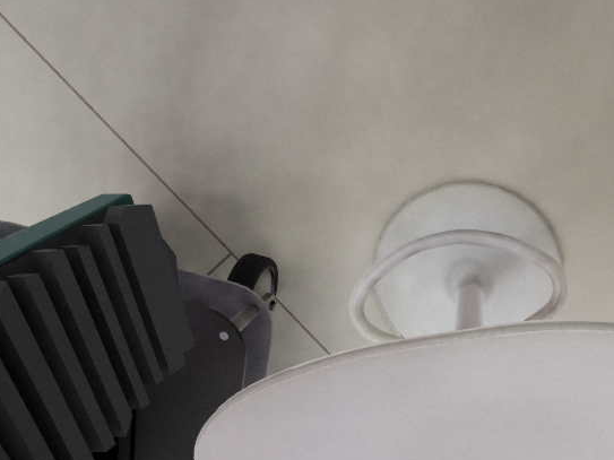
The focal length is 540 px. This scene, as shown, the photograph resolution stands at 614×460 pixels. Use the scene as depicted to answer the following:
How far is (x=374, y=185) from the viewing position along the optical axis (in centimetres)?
107.1

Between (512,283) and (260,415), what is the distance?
29.27 inches

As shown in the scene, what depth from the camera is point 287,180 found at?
1121 mm

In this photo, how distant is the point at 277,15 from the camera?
1064 mm

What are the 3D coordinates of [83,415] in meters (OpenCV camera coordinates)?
(-0.024, 0.022, 0.068)

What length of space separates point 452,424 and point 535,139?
0.749 meters

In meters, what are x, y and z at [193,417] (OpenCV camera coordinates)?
(-0.155, 0.281, 0.833)

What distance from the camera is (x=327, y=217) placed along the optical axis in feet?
3.651

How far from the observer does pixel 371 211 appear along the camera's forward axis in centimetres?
108.3

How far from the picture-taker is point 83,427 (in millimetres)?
68

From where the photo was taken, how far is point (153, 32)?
113.8cm

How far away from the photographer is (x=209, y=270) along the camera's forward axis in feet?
3.979

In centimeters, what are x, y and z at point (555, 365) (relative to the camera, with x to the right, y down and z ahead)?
(16.3, 8.7, 31.8)

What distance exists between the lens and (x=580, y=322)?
308mm
